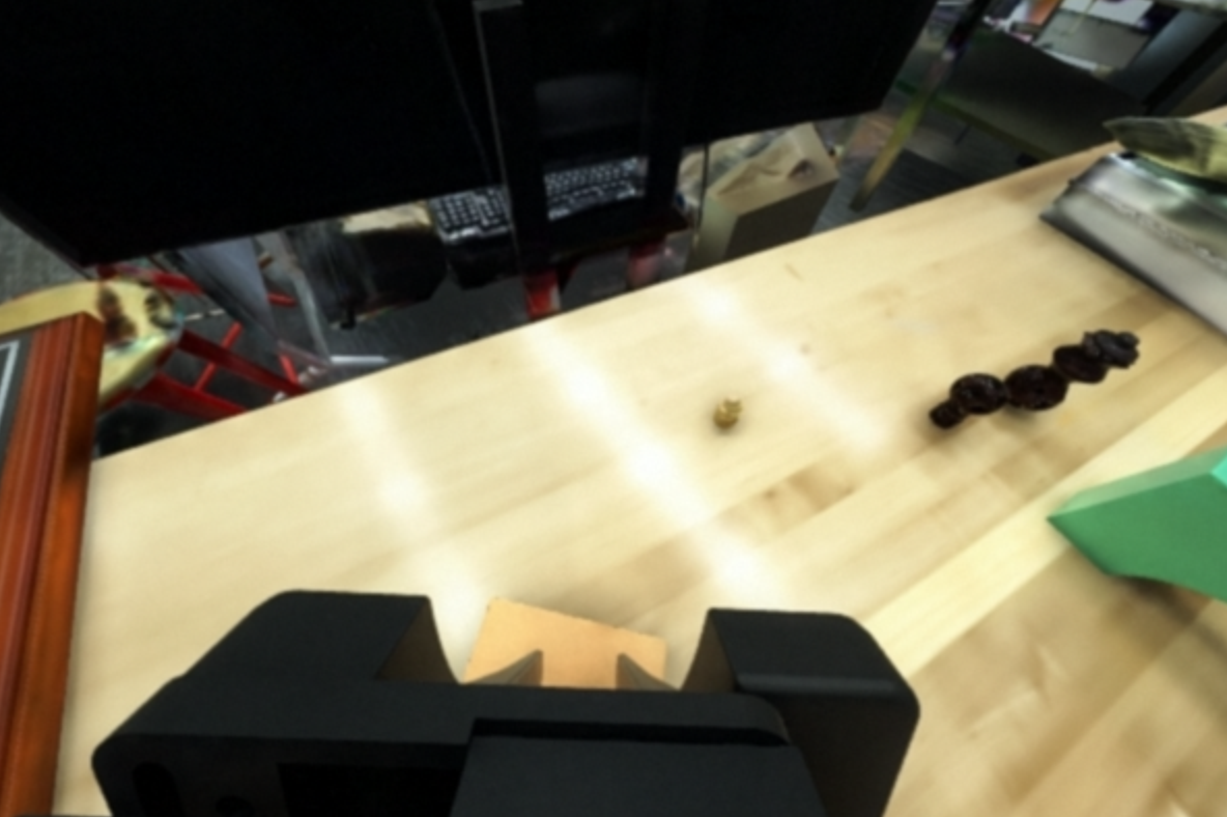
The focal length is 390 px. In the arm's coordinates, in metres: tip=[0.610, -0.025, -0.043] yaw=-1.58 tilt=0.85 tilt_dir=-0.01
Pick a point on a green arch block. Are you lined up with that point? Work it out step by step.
Green arch block: at (1213, 531)
Where the gripper would land if lowered straight down: (580, 660)
Gap right in the image ≈ 0.282 m
Gap up in the image ≈ 0.058 m
Image right, in the arm's axes = (cos(yaw), sin(yaw)) = (cos(-1.58), sin(-1.58)) = (-0.009, -1.000)
Image up, in the arm's axes = (-sin(yaw), cos(yaw)) = (1.000, -0.009)
Move = gap right · image right + gap up · image up = 0.282 · (-0.009, -1.000) + 0.058 · (1.000, -0.009) = (0.055, -0.283) m
New position = tip + move = (0.610, -0.025) + (0.055, -0.283) = (0.665, -0.308) m
Distance to move = √(0.055² + (-0.283)²) = 0.288 m
Lined up (within 0.02 m)? 0.288 ≥ 0.02, so no
